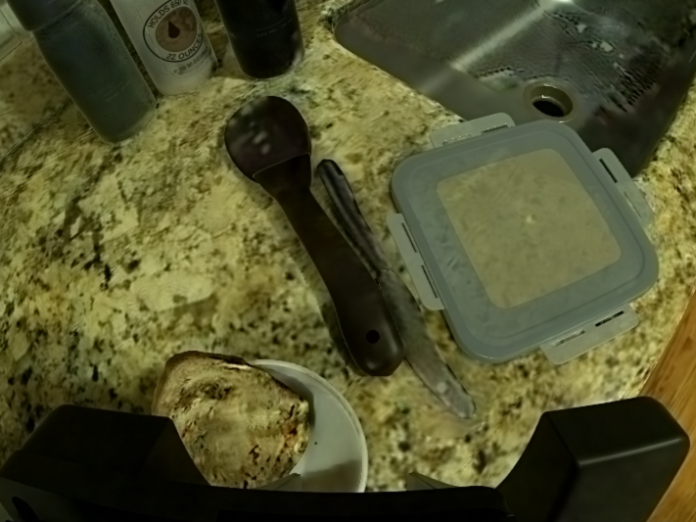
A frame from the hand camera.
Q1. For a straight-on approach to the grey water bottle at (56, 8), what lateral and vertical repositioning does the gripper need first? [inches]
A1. Jog 9.2 in to the left and 8.7 in up.

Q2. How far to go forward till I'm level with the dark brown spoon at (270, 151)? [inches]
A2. Around 10.2 in to go.

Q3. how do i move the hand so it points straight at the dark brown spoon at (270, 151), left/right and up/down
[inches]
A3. That's 2.7 in to the left and 3.3 in up.

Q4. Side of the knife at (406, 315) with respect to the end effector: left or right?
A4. Right for the knife at (406, 315).

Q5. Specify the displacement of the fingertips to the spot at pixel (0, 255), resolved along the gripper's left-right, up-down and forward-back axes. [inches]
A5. 14.1 in to the left, 0.0 in up and 8.7 in forward in the gripper frame.

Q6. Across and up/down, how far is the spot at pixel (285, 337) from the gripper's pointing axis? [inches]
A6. The in-plane displacement from the gripper axis to the spot at pixel (285, 337) amounts to 1.8 in to the left and 1.0 in down.

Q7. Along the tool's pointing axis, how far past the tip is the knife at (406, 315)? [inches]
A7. Approximately 5.7 in.

